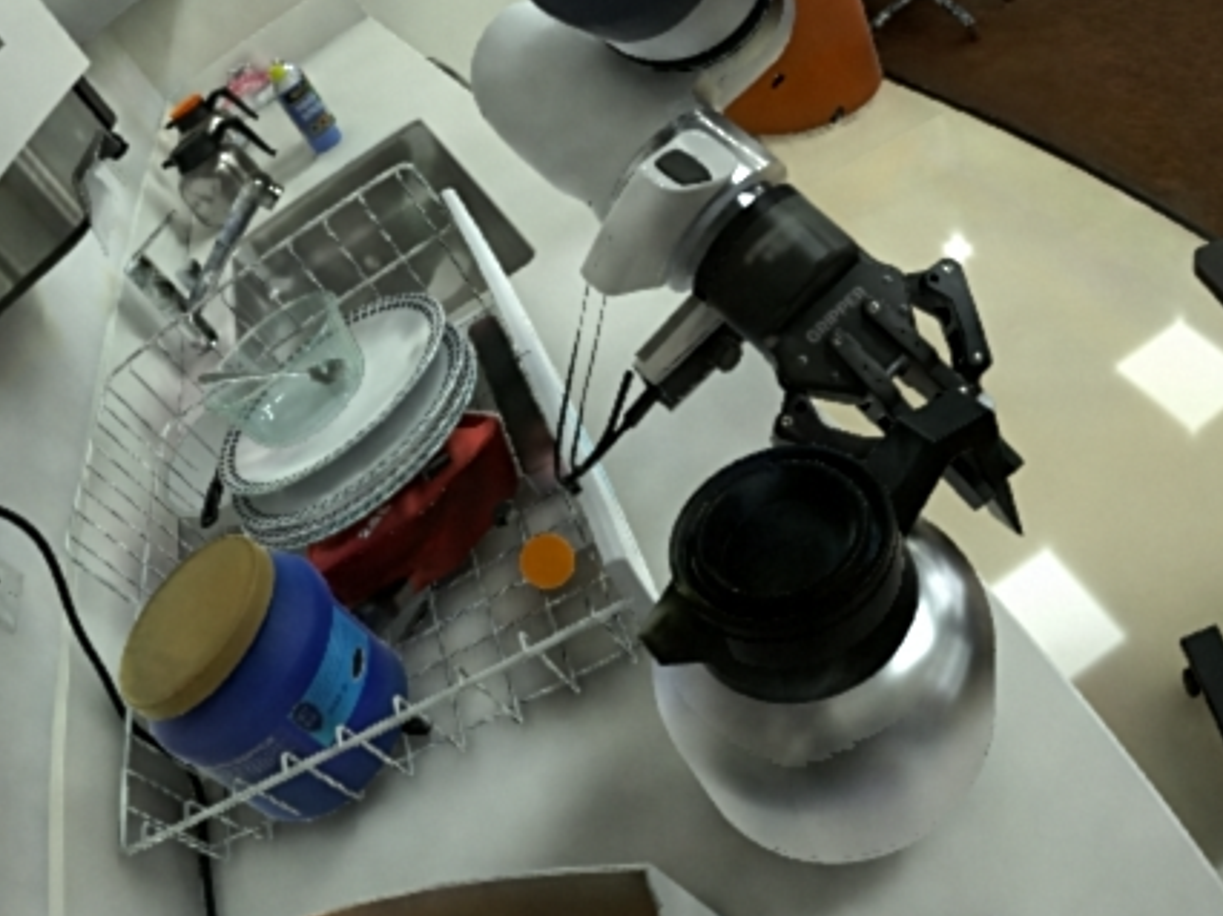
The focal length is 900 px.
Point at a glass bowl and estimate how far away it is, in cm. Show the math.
Position in the image: (302, 340)
Edge pixels: (238, 429), (345, 322)
Size in pixels = sqrt((345 - 238)**2 + (429 - 322)**2) = 151 px
Real size ~ 13.6 cm
Distance = focal length * real size / size in pixels = 900 * 13.6 / 151 = 81.1 cm
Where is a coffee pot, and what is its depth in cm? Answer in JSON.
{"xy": [819, 624], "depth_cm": 31.4}
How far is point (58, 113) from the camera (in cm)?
71.7
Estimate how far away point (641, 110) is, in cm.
39.6
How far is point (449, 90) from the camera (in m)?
1.473
